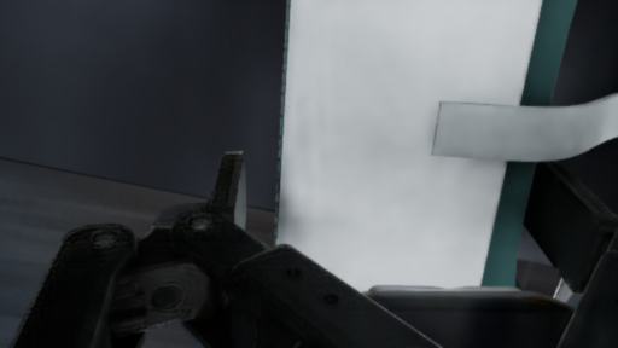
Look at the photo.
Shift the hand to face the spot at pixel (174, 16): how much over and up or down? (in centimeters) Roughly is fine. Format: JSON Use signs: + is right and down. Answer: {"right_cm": -7, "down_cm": -4}
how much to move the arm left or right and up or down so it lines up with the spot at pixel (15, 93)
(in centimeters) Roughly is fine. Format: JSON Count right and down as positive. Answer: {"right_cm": -14, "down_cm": -1}
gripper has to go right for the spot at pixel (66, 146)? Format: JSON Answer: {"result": false}
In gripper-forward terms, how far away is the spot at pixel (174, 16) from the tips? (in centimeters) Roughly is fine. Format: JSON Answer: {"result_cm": 5}
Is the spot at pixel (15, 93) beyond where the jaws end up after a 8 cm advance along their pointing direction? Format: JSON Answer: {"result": false}
